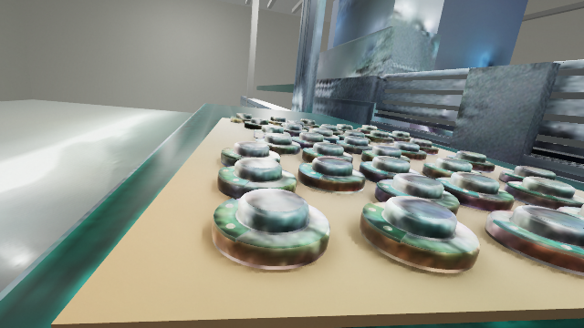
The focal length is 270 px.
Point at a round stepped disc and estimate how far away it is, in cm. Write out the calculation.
Location: (276, 223)
Edges: (211, 229), (330, 229)
Apparent size = 330 - 211 = 119 px
True size: about 3.1 cm
Depth = focal length * true size / apparent size = 270 * 3.1 / 119 = 7.0 cm
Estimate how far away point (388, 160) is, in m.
0.14
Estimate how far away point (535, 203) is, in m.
0.13
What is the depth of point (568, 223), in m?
0.08
